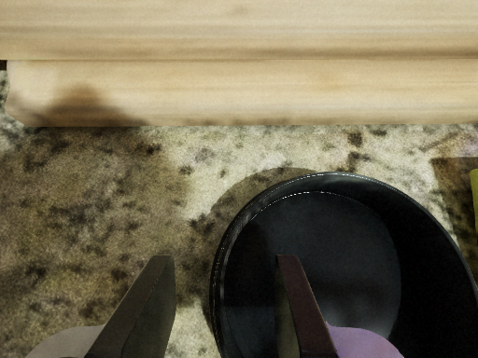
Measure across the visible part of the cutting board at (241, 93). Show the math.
Physical size ≈ 3.3 cm
Opposite edges: (241, 59), (241, 125)
Size in the image = 125 − 59 = 66 px
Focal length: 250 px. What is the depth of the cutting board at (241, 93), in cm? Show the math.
Distance = focal length × physical size ÷ size in the image = 250 × 3.3 ÷ 66 = 12.5 cm
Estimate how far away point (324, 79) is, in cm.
12.6
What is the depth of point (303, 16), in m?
0.116
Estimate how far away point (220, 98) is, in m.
0.122
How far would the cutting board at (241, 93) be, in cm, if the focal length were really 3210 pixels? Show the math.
Distance = focal length × physical size ÷ size in the image = 3210 × 3.3 ÷ 66 = 160.5 cm
